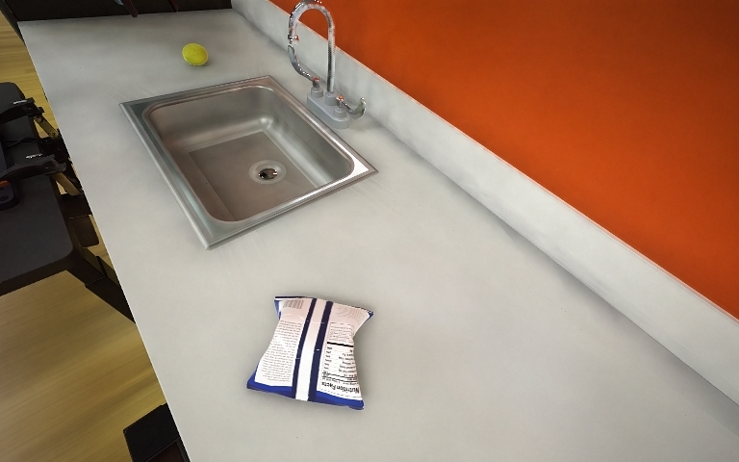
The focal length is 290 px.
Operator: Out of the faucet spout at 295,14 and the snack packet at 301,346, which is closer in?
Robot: Weighing the faucet spout at 295,14 against the snack packet at 301,346 for camera distance, the nearer is the snack packet.
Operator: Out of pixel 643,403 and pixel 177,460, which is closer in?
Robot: Weighing pixel 643,403 against pixel 177,460 for camera distance, the nearer is pixel 177,460.
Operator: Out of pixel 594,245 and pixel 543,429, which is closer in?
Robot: Weighing pixel 594,245 against pixel 543,429 for camera distance, the nearer is pixel 543,429.
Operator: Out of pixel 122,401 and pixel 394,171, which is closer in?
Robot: Weighing pixel 122,401 against pixel 394,171 for camera distance, the nearer is pixel 394,171.
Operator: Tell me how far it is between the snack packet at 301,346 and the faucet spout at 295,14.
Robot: The distance of the snack packet at 301,346 from the faucet spout at 295,14 is about 58 centimetres.
